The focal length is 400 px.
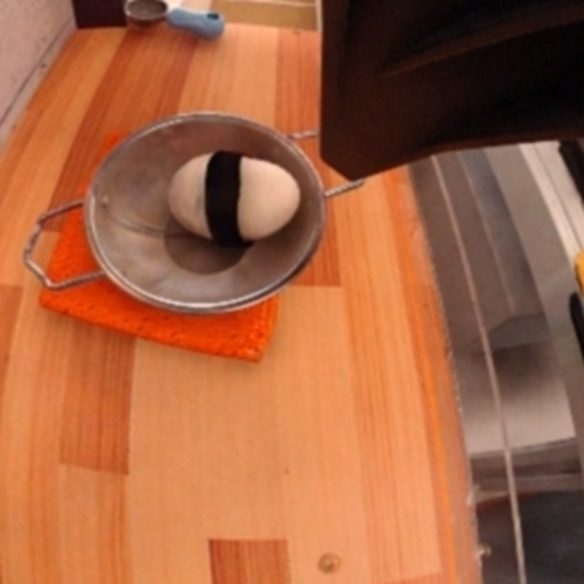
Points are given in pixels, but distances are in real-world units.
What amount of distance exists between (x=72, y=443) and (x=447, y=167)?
545mm

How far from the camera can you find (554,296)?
9.07 inches

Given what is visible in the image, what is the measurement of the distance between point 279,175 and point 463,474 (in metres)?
0.15

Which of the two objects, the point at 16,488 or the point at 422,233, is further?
the point at 422,233

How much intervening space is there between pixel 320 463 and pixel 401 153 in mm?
121

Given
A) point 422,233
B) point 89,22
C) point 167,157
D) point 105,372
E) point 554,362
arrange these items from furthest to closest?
point 554,362 > point 89,22 > point 422,233 > point 167,157 > point 105,372

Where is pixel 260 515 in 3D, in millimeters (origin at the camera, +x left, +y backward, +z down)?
(14, -139, 87)

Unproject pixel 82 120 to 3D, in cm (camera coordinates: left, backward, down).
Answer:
(12.8, -20.1, -9.6)

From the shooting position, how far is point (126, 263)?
15.1 cm

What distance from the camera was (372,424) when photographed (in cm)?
15.8

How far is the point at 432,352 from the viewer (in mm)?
174

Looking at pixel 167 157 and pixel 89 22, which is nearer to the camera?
pixel 167 157

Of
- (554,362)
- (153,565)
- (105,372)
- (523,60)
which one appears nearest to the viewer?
(523,60)

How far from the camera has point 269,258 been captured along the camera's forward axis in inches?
6.68

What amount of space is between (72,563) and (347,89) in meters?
0.18

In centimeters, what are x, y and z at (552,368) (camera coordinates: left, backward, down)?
(-41.2, -54.6, 14.1)

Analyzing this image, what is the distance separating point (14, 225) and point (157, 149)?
0.288ft

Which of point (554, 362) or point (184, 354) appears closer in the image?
point (184, 354)

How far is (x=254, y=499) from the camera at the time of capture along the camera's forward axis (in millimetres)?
141

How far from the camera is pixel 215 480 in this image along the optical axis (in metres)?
0.14

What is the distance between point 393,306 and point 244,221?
7.9 centimetres

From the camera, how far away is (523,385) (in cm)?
52.9

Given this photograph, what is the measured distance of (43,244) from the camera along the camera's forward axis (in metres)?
0.17
